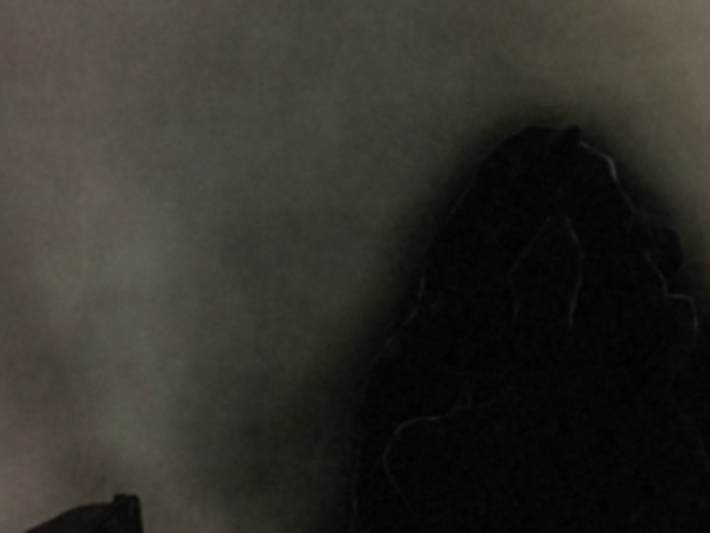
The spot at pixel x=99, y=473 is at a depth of 10.9cm.
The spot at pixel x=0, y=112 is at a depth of 10.1cm.
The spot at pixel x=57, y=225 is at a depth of 10.3cm.
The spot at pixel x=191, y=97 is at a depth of 9.8cm.
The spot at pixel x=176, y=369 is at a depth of 10.5cm.
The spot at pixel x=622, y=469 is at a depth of 7.7cm.
